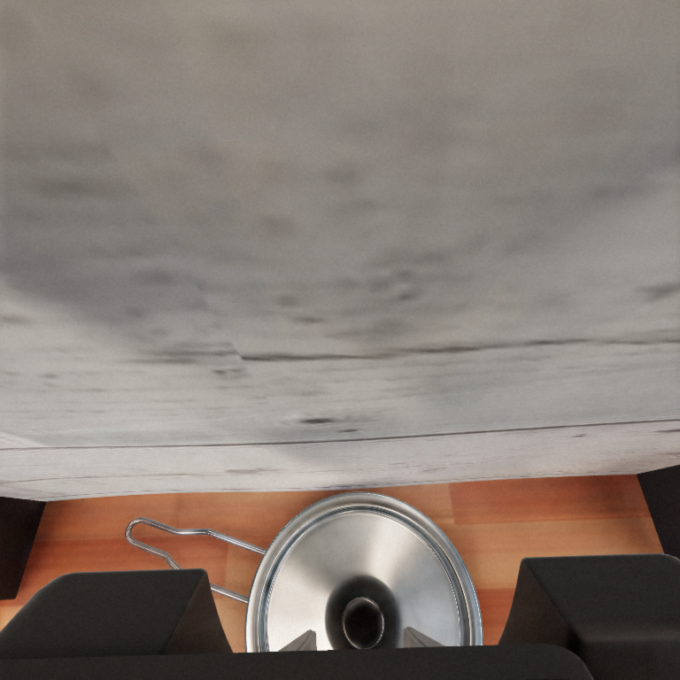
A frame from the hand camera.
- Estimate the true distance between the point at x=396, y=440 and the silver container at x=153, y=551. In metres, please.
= 0.138
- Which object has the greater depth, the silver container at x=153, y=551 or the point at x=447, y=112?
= silver container at x=153, y=551
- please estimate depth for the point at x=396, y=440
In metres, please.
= 0.105
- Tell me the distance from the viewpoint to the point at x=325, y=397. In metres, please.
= 0.069
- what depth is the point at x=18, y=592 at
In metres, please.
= 0.192
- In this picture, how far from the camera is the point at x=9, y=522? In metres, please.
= 0.188
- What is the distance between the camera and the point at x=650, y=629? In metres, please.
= 0.038
